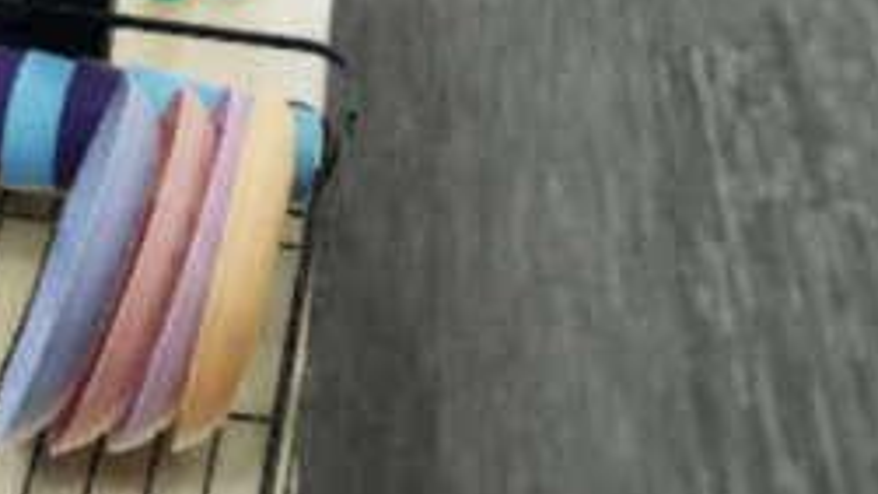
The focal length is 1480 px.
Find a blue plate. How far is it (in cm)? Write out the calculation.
Position in the image: (131, 162)
Edge pixels: (25, 437), (145, 95)
Size in pixels = sqrt((145 - 25)**2 + (437 - 95)**2) = 362 px
Actual size ~ 15.2 cm
Depth = focal length * actual size / size in pixels = 1480 * 15.2 / 362 = 62.1 cm
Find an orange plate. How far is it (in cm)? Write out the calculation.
Position in the image: (232, 310)
Edge pixels: (204, 437), (283, 101)
Size in pixels = sqrt((283 - 204)**2 + (437 - 101)**2) = 345 px
Actual size ~ 15.0 cm
Depth = focal length * actual size / size in pixels = 1480 * 15.0 / 345 = 64.3 cm
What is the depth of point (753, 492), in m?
1.732
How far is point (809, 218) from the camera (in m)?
2.055
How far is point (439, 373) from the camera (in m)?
1.768
